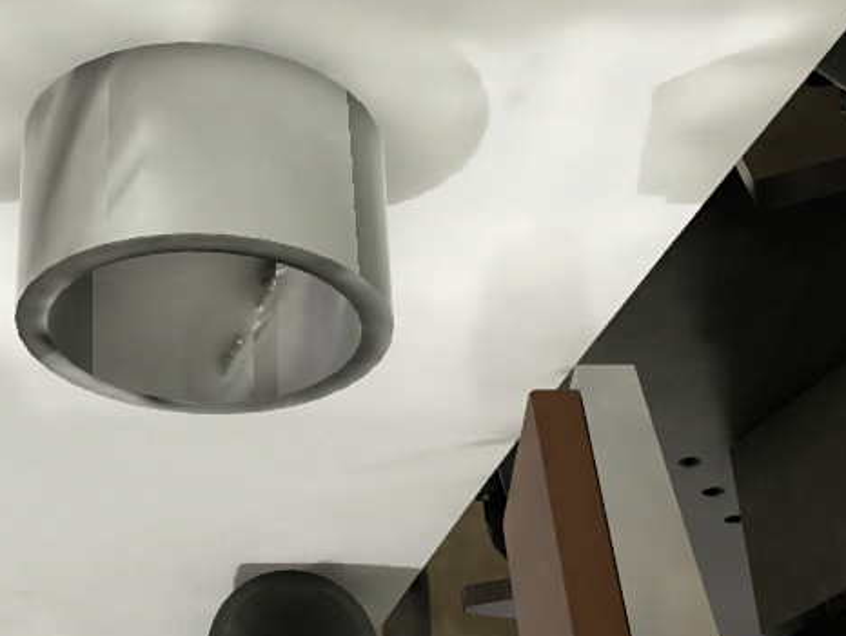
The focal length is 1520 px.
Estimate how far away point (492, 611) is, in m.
0.687
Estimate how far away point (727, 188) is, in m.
0.390
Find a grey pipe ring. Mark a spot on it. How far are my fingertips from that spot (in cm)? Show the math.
Where the fingertips would meet: at (185, 455), depth ~ 10.2 cm
Grey pipe ring: at (276, 271), depth ~ 11.8 cm
Ahead = object depth - fingertip depth = 11.8 - 10.2 = 1.6 cm
Right of the fingertips ~ 0.6 cm
Down from the fingertips ~ -1.2 cm
Total distance = sqrt(ahead**2 + right**2 + down**2) = sqrt(1.6**2 + 0.6**2 + (-1.2)**2) = 2.1 cm
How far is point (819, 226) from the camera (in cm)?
40.5
